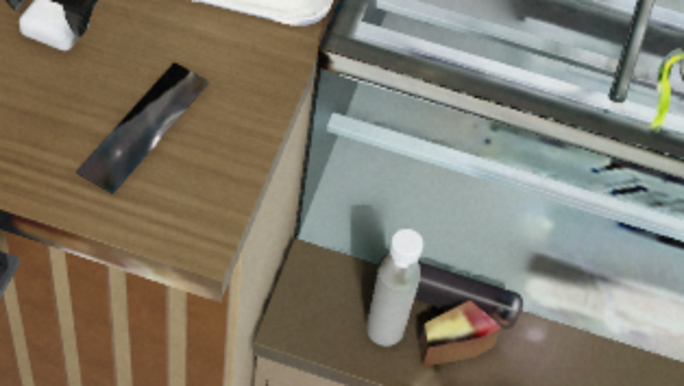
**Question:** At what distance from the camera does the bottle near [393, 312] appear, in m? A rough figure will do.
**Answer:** 1.6

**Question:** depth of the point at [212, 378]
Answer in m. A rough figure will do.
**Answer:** 1.7

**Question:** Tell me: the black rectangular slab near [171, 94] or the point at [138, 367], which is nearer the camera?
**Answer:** black rectangular slab near [171, 94]

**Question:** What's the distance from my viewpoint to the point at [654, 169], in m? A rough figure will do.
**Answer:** 1.5

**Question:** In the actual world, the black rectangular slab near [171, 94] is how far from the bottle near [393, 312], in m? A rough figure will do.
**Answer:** 0.4

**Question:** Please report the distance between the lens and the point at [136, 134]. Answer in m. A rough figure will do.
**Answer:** 1.4

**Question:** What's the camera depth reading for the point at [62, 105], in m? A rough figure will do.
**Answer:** 1.4

